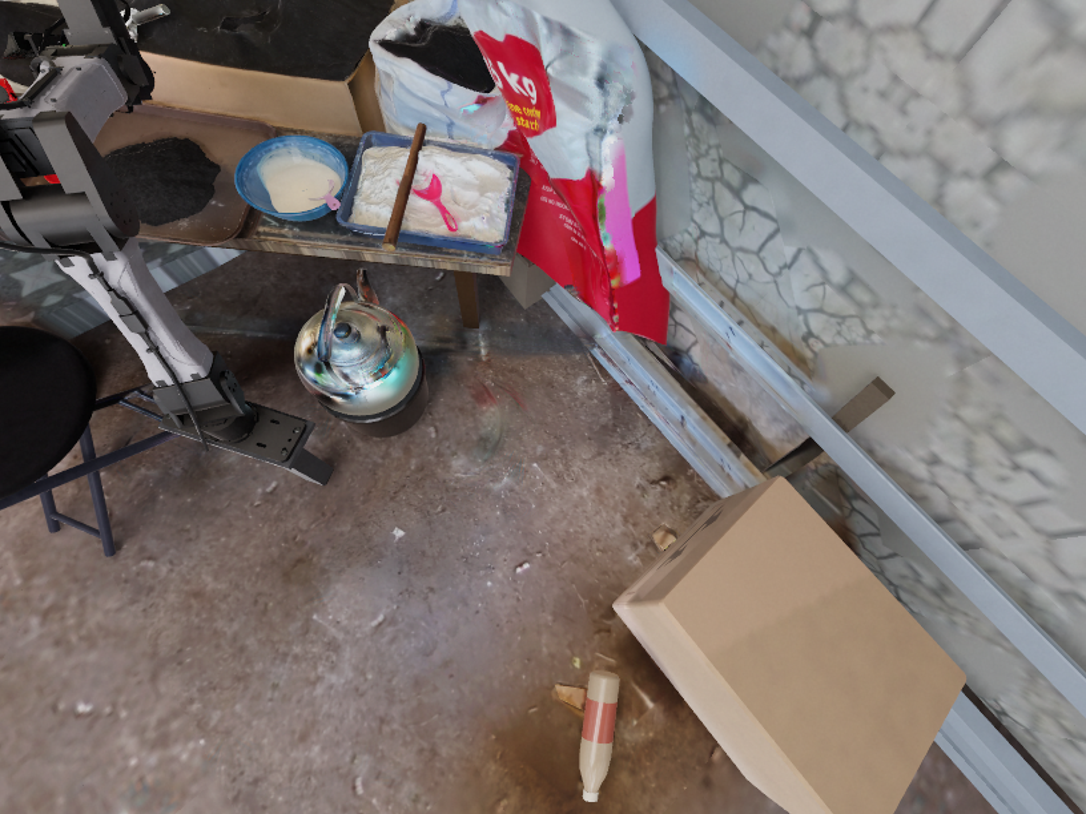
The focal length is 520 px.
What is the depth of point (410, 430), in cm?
126.3
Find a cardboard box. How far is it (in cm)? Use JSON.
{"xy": [859, 664], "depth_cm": 80.7}
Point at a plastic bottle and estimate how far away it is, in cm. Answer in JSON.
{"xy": [603, 726], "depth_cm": 100.1}
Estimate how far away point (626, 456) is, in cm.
129.8
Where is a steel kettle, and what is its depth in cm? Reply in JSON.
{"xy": [369, 347], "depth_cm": 96.1}
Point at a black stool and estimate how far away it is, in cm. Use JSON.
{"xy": [8, 442], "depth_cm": 78.9}
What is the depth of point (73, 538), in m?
1.076
